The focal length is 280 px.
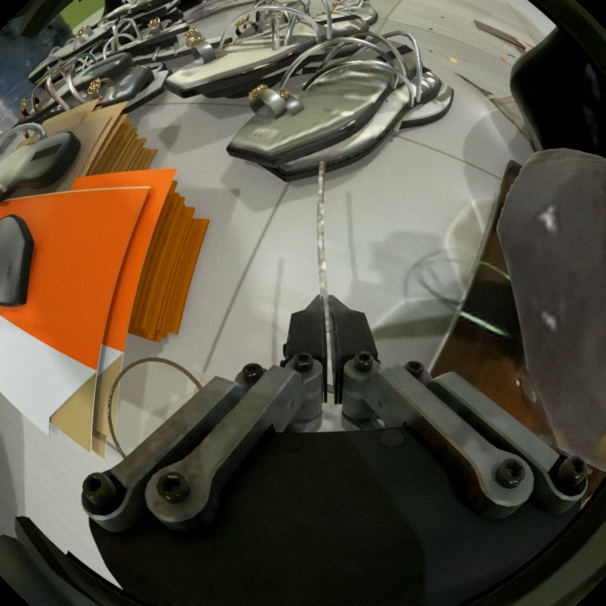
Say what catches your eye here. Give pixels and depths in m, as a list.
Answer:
- thin silver strip (320, 260): 0.134 m
- heaped sandal (194, 81): 0.199 m

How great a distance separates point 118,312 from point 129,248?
1.63 inches

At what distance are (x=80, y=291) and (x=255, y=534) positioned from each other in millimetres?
187

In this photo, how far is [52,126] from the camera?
0.664ft

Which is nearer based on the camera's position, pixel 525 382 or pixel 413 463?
pixel 413 463

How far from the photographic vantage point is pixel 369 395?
0.210 feet

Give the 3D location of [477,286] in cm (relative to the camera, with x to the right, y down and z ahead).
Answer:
(13.8, -1.3, 19.3)

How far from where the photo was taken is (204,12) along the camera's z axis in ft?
1.20

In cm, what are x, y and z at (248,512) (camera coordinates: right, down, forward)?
(-0.9, 3.4, 3.6)

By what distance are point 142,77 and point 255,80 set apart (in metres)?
0.16

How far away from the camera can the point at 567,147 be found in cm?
14.3

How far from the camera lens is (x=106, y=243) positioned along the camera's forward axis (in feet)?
0.50

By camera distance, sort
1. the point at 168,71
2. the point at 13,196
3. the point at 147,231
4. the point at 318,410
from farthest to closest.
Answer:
the point at 168,71 → the point at 13,196 → the point at 147,231 → the point at 318,410

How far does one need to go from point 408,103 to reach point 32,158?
1.280 feet

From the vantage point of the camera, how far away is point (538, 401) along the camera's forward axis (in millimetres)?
167

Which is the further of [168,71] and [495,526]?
[168,71]

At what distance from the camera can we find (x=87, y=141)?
0.18m

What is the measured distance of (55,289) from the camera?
149 mm
